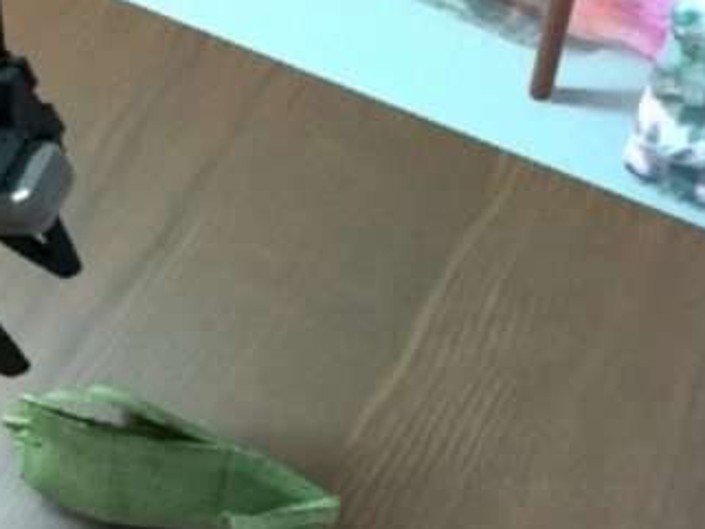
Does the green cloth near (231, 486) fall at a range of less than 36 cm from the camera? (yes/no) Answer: no
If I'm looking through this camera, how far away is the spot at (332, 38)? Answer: 128.7 cm
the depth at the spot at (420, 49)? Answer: 128.5 cm
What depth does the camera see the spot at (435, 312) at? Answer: 95.3 cm
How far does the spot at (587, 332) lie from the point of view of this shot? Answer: 94.9 cm
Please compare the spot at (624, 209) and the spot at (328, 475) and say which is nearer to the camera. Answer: the spot at (328, 475)
